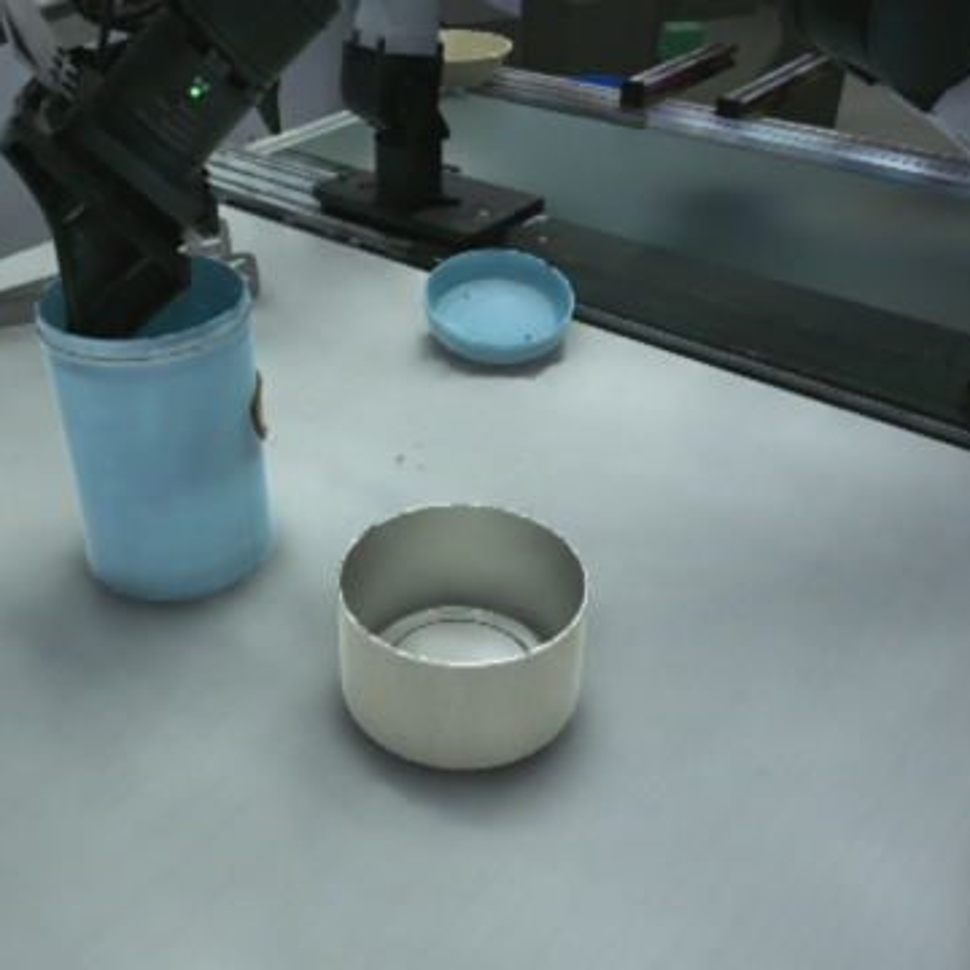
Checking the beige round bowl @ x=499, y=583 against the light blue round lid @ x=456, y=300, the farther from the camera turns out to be the light blue round lid.
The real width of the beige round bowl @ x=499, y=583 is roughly 10.8 cm.
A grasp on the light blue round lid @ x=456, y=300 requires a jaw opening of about 11.1 cm.
